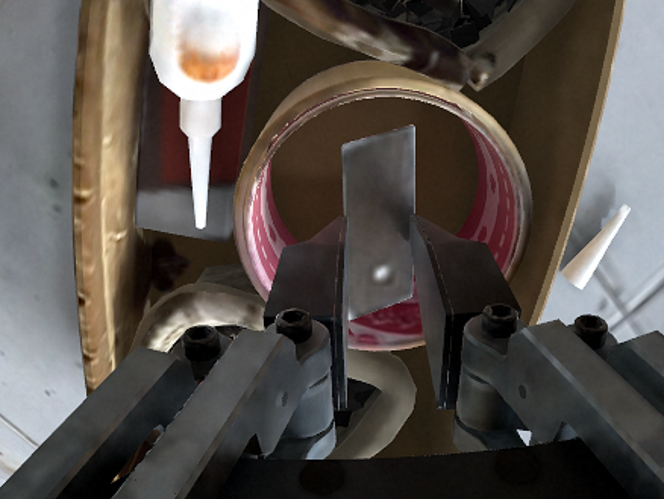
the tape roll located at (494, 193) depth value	17 centimeters
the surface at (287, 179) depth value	19 centimeters
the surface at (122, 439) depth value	5 centimeters
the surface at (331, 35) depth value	13 centimeters
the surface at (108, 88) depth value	13 centimeters
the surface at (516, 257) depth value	15 centimeters
